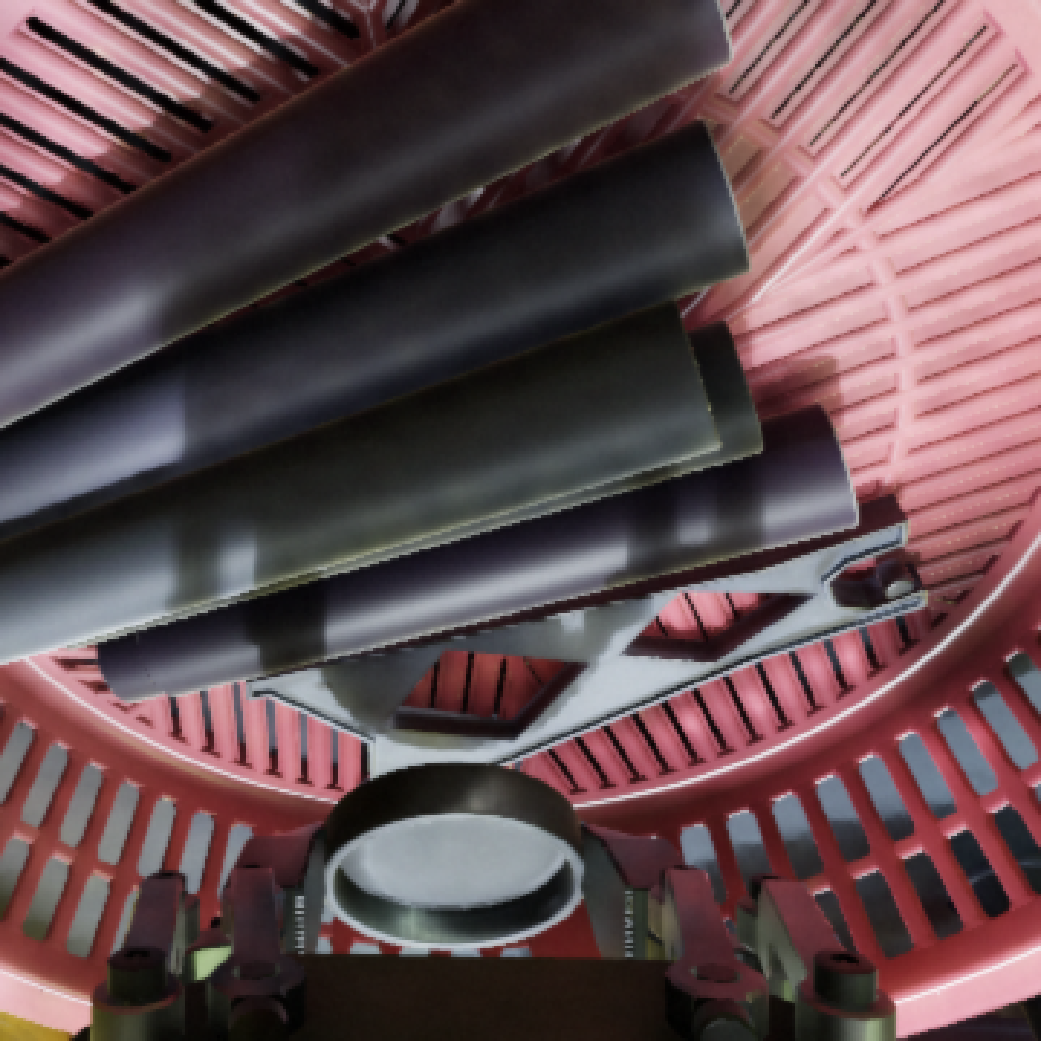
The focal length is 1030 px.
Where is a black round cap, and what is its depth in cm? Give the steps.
Pixel: (469, 866)
Edges: (323, 854), (583, 854)
Size in the image = 583 − 323 = 260 px
True size ≈ 5.1 cm
Depth = focal length × true size / size in the image = 1030 × 5.1 / 260 = 20.2 cm
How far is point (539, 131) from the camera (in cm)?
13.9
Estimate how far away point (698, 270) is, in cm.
15.2
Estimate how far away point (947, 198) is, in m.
0.169
